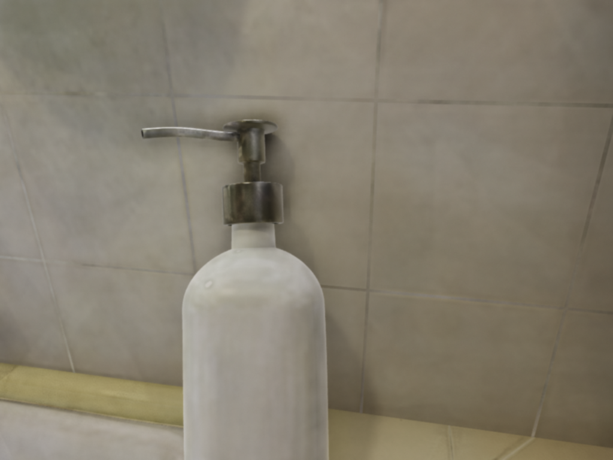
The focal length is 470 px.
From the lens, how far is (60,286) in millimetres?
321

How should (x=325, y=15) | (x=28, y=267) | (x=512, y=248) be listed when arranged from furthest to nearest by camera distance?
1. (x=28, y=267)
2. (x=512, y=248)
3. (x=325, y=15)

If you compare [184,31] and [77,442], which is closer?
[184,31]

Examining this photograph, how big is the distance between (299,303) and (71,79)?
0.18 m

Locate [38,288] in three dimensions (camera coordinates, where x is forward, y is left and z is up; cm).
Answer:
(32.6, 18.7, -4.1)

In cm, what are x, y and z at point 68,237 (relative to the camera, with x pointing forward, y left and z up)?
(30.3, 15.4, -0.5)

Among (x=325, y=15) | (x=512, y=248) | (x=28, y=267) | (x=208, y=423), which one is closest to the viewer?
(x=208, y=423)

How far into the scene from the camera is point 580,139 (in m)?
0.22

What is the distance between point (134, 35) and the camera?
242 mm

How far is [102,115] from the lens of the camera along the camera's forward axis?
26.3 cm

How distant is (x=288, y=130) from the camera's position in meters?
0.25

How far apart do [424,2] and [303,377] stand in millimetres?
174

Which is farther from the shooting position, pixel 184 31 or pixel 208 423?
pixel 184 31

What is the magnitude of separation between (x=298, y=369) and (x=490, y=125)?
14.6 centimetres

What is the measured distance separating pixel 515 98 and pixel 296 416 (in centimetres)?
17.5

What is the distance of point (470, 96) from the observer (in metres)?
0.22

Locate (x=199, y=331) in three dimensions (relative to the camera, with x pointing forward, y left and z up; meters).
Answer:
(0.203, 0.046, -0.044)

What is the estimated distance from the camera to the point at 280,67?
0.768ft

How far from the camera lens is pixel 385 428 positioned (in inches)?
11.96

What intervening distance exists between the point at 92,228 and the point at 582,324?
295 millimetres

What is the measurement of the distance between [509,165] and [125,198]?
216 mm

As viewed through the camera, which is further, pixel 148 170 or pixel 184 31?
pixel 148 170

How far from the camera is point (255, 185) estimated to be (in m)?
0.22
